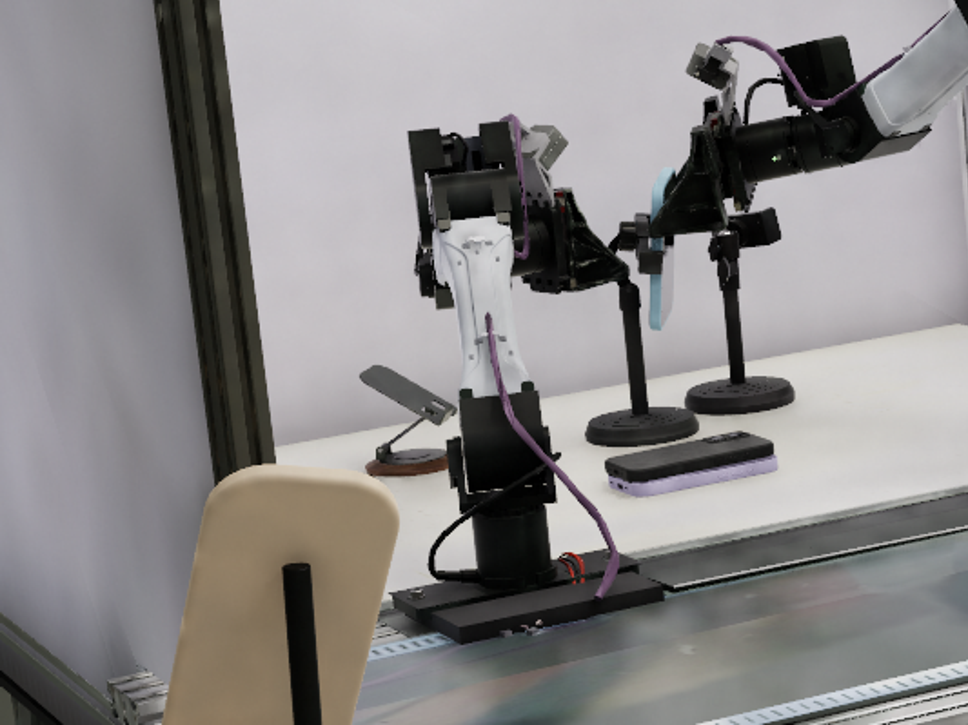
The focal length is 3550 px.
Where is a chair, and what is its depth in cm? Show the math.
Location: (306, 589)
Endpoints: (189, 583), (377, 621)
Apparent span = √((377 − 189)² + (621 − 583)²) = 192 px
Real span ≈ 12.4 cm
Depth = focal length × real span / apparent span = 3550 × 12.4 / 192 = 229.3 cm
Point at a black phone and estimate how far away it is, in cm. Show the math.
Location: (725, 446)
Endpoints: (606, 473), (771, 440)
Apparent span = √((771 − 606)² + (473 − 440)²) = 168 px
Real span ≈ 16.0 cm
Depth = focal length × real span / apparent span = 3550 × 16.0 / 168 = 338.1 cm
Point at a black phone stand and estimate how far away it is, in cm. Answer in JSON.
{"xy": [736, 389], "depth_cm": 362.6}
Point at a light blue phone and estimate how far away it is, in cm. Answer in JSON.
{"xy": [658, 288], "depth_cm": 346.9}
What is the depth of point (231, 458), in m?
2.487
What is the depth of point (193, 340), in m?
2.545
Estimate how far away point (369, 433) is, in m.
3.692
